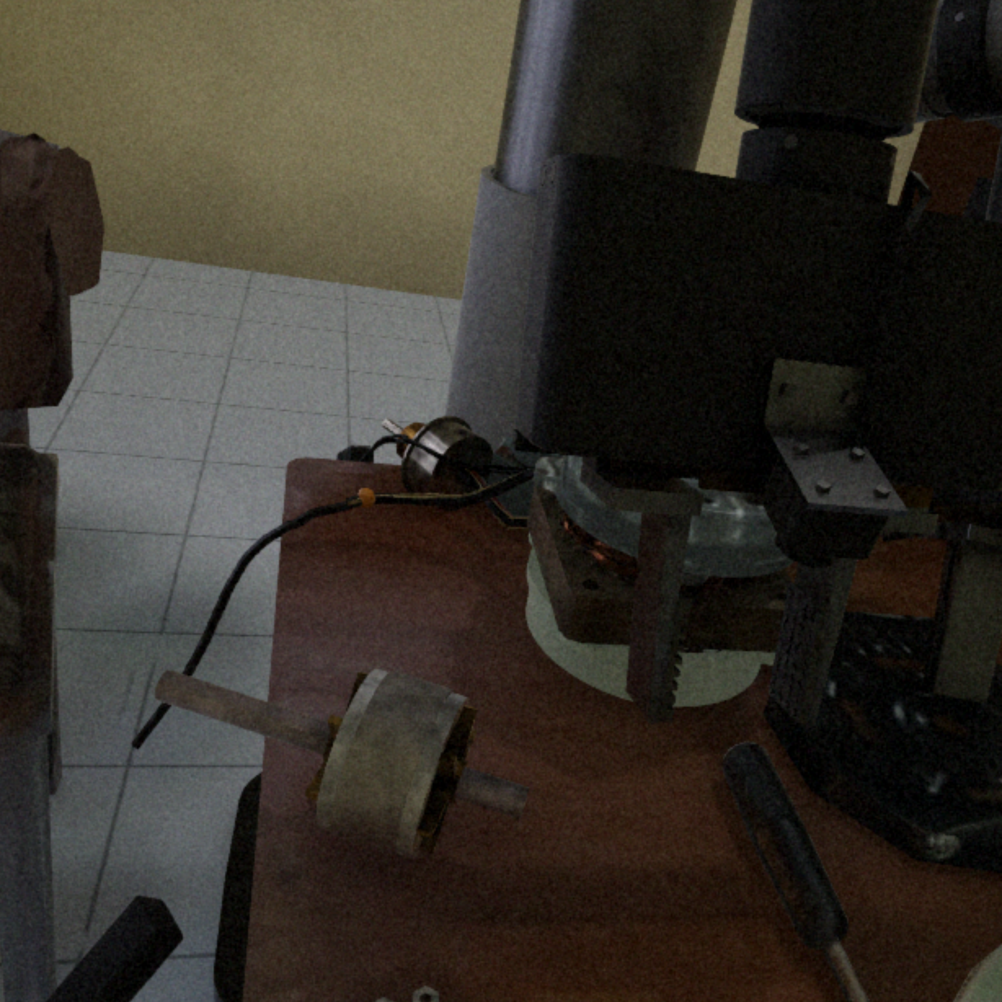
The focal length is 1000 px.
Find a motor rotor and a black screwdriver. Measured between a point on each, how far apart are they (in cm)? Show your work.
Motor rotor: pixel (376, 803), depth ≈ 28.6 cm
Black screwdriver: pixel (758, 803), depth ≈ 34.3 cm
Difference across the image ≈ 12.1 cm
Depth difference = 34.3 - 28.6 = 5.7 cm
Total distance = √(difference across the image² + depth difference²) = √(12.1² + 5.7²) = 13.4 cm
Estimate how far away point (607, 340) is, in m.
0.251
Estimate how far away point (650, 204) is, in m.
0.245
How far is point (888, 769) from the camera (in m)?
0.379
